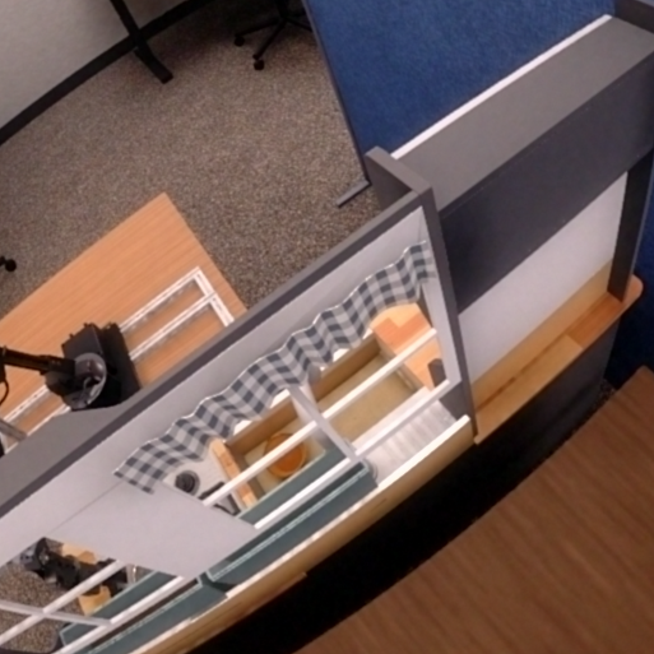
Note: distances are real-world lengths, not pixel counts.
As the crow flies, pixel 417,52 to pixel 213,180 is 50.8 inches.
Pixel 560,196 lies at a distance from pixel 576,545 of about 15.0 inches.
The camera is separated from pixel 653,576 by 19.6 inches.
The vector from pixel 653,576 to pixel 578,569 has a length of 3.5 inches.
